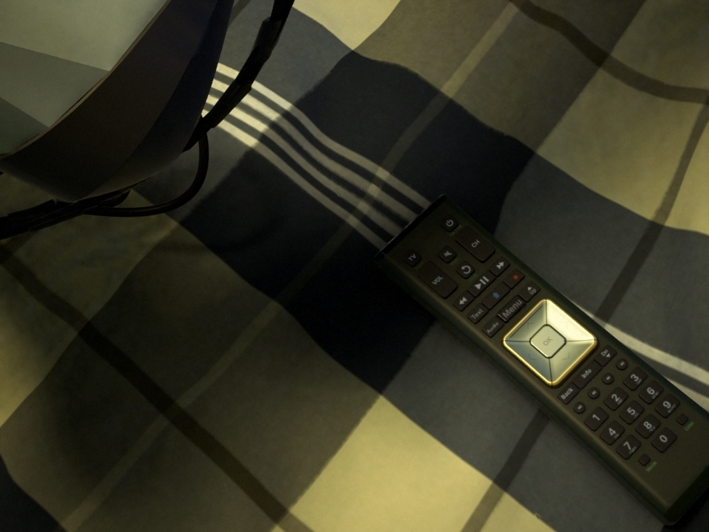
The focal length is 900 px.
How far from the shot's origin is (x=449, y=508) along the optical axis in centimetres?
42.2

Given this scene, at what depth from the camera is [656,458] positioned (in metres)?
0.39

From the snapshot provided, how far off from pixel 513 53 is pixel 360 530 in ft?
0.92

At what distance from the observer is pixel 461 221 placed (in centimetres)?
45.5

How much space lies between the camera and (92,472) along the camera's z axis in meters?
0.44

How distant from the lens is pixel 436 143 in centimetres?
50.4

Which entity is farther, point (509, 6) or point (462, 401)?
point (509, 6)

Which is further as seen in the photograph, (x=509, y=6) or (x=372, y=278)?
(x=509, y=6)

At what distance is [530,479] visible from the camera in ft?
1.40

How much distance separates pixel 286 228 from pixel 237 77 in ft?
0.45

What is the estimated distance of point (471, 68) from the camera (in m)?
0.52

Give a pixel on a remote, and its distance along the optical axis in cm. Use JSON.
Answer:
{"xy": [609, 379], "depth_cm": 40.8}

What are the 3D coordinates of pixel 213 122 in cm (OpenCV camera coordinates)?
(-5.8, -5.9, 37.1)

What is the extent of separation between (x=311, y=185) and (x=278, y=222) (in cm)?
3.1

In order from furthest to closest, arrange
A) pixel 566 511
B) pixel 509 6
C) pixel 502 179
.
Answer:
pixel 509 6
pixel 502 179
pixel 566 511

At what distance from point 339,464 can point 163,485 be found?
3.40 inches

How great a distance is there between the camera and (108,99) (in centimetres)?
27.7

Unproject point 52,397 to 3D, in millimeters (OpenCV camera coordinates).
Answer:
(-158, 69, 467)
